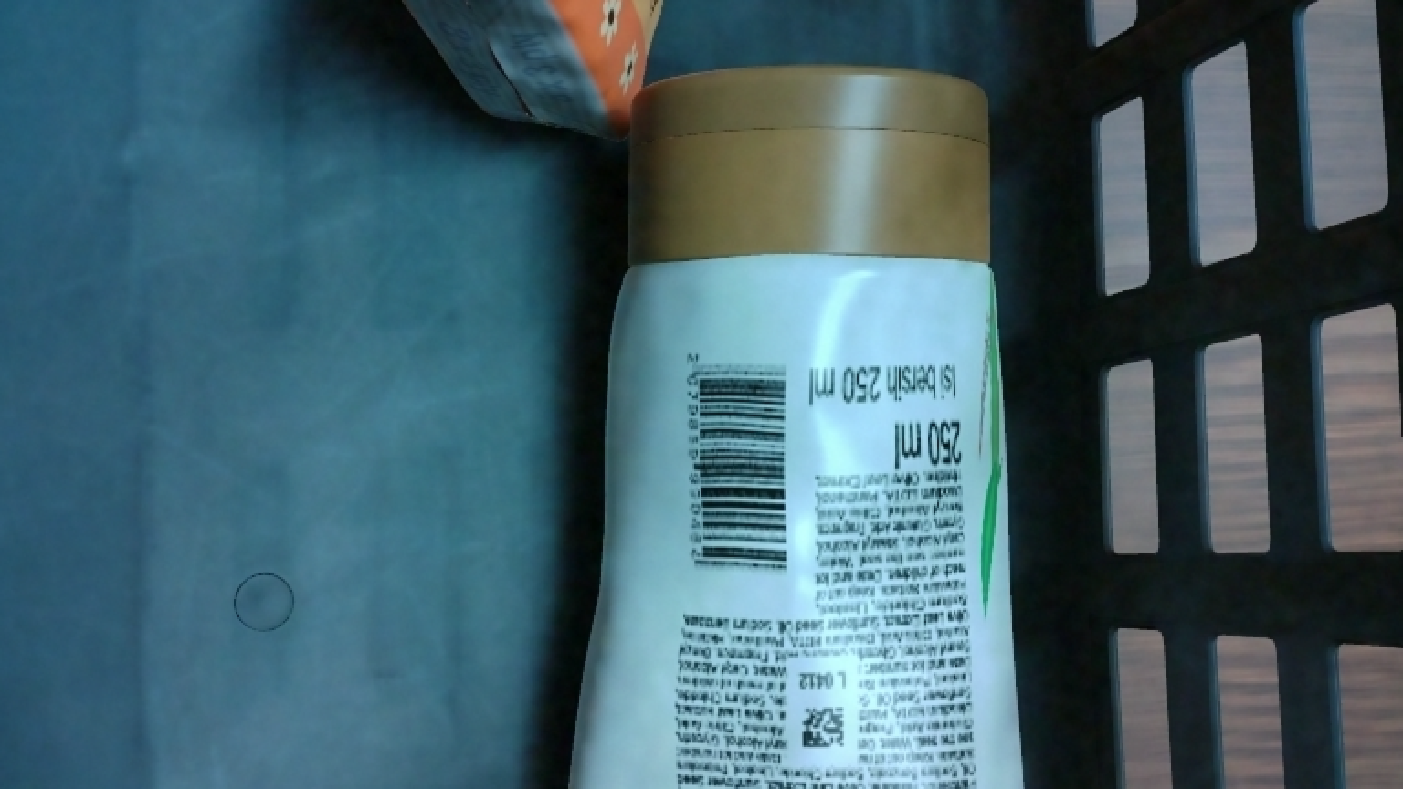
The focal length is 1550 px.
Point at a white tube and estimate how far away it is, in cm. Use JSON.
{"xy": [870, 541], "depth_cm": 18.3}
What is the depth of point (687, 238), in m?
0.19
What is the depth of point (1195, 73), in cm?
27.8
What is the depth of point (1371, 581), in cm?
16.3
